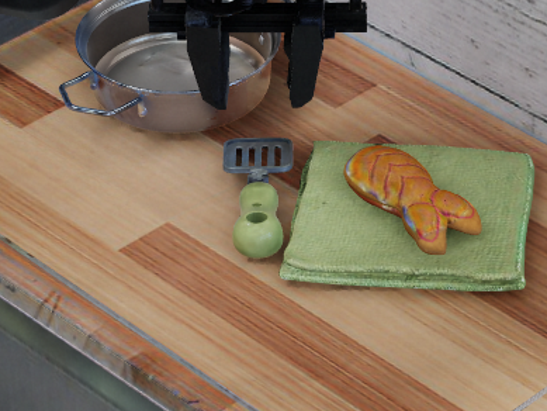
[request] What's the camera's distance to the green handled utensil at [262, 196]? I need it in feet. Roughly is fine.
[reply] 4
[request] What's the distance from my viewpoint to the spot at [141, 235]? I need it in feet. Roughly is fine.
[reply] 4
[request] For this image, determine the depth of the spot at [191, 224]. I need it in feet. Roughly is fine.
[reply] 4
[request] Is the spot at [163, 128] more distant from the camera than 2 feet?
[reply] yes
